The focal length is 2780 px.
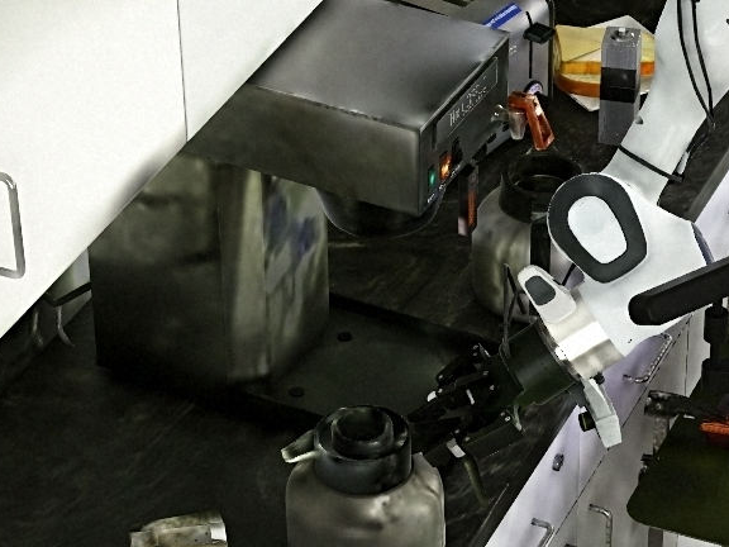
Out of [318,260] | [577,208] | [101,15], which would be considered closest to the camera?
[101,15]

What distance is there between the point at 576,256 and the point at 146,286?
55.3 cm

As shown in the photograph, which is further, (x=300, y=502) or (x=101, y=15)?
(x=300, y=502)

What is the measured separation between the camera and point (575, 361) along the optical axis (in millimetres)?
2791

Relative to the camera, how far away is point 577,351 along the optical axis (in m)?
2.788

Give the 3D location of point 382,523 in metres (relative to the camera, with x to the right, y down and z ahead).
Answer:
(0.019, 0.253, 2.812)

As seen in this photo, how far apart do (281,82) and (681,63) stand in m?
0.411

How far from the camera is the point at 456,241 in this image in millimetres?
3415

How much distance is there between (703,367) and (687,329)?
102.0cm

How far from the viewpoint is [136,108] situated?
2638 mm

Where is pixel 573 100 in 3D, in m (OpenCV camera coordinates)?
(0.277, -0.229, 3.682)

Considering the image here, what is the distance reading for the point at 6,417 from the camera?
3.143 meters

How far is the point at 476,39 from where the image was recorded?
2.937 meters

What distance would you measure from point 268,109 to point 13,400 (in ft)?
1.725

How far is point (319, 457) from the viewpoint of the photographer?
282.1cm

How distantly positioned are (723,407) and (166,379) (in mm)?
669

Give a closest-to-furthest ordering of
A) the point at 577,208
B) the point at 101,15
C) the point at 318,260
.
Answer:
the point at 101,15
the point at 577,208
the point at 318,260

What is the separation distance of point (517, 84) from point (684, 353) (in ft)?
1.387

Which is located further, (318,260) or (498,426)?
(318,260)

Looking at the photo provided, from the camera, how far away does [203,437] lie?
310.5 centimetres

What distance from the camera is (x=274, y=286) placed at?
3.082 metres

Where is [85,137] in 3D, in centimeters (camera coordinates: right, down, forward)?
(-25.7, -12.5, 255.6)

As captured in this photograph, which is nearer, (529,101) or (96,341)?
(529,101)
